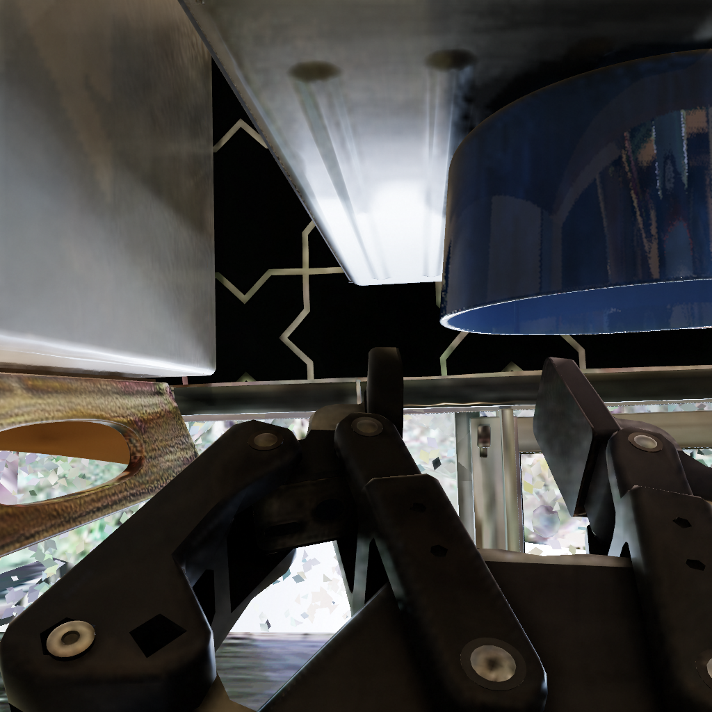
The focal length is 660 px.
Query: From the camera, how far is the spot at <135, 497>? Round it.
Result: 35 centimetres.
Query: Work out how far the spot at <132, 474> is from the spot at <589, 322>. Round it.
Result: 25 centimetres.
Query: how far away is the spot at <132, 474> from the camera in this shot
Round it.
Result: 35 centimetres.
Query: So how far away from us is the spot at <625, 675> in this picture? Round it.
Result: 8 centimetres.
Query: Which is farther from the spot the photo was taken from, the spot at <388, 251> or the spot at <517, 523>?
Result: The spot at <517, 523>.
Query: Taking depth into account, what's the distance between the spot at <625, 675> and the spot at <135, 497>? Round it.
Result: 31 centimetres.
